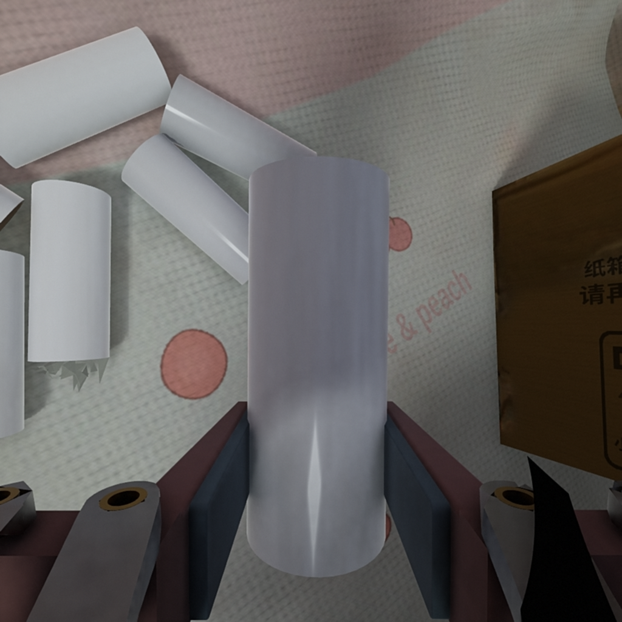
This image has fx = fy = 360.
### Check: the white paper tube near (307, 373) nearer than 2 inches to camera?
no

### Let me check the distance from the spot at (229, 271) to the white paper tube near (307, 373). Give it in inches. Digits only.
7.0

### Tell me the distance from the camera to the spot at (109, 124). Give it in inches. Digits only.
8.6

### The spot at (229, 271) — depth (inches)? Digits only.
9.8

### Would the spot at (113, 61) be more than 17 inches from the camera in this shot?
no

